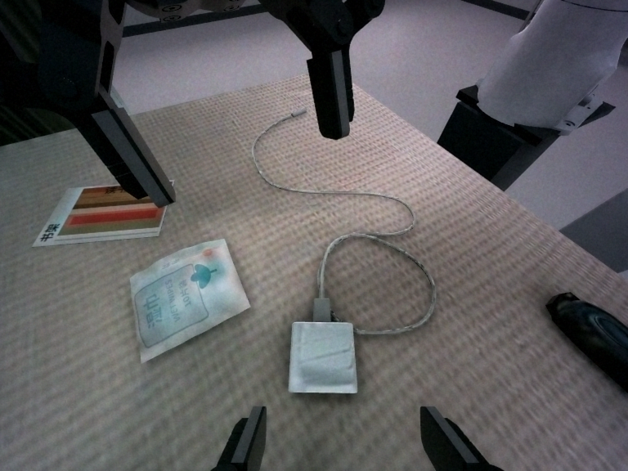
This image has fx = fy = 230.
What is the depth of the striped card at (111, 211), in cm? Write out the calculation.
True size ~ 14.0 cm
Endpoints: (49, 217), (167, 207)
Apparent size = sqrt((167 - 49)**2 + (217 - 207)**2) = 118 px
Depth = focal length * true size / apparent size = 230 * 14.0 / 118 = 27.3 cm
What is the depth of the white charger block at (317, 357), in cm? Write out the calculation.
True size ~ 5.0 cm
Endpoints: (290, 357), (354, 357)
Apparent size = 354 - 290 = 64 px
Depth = focal length * true size / apparent size = 230 * 5.0 / 64 = 18.0 cm
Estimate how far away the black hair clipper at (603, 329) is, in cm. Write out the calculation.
True size ~ 4.0 cm
Endpoints: (583, 352), (615, 317)
Apparent size = sqrt((615 - 583)**2 + (352 - 317)**2) = 47 px
Depth = focal length * true size / apparent size = 230 * 4.0 / 47 = 19.6 cm
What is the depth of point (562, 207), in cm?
123.0
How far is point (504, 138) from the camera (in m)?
0.393
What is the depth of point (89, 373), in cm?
19.8
